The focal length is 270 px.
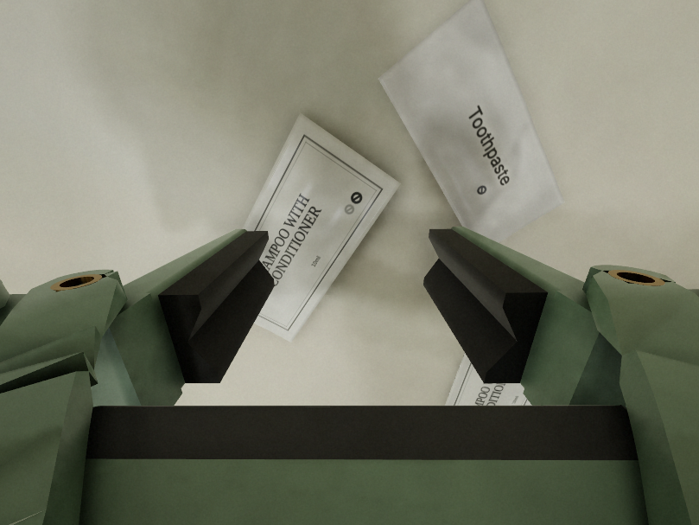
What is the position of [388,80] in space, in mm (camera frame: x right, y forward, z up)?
(14, 104, 65)

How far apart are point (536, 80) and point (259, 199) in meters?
0.11

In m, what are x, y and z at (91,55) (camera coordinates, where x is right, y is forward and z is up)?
(-0.093, 0.100, 0.073)

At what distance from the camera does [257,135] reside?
0.11 meters

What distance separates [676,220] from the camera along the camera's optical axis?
12.5cm

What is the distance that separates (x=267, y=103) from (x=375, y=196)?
0.176 feet

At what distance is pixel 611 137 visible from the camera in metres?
0.11

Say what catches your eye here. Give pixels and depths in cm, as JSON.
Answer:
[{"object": "white toothpaste packet", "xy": [471, 155], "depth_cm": 11.1}]

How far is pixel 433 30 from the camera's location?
0.10m

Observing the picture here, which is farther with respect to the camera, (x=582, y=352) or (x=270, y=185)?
(x=270, y=185)

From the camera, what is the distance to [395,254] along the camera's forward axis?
0.419ft

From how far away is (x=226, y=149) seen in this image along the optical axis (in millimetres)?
111

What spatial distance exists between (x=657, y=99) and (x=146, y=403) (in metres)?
0.18

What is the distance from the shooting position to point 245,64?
0.10 metres

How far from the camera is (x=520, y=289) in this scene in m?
0.05

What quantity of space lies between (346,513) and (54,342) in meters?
0.03

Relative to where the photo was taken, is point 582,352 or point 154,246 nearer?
point 582,352

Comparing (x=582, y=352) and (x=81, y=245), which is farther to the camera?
(x=81, y=245)
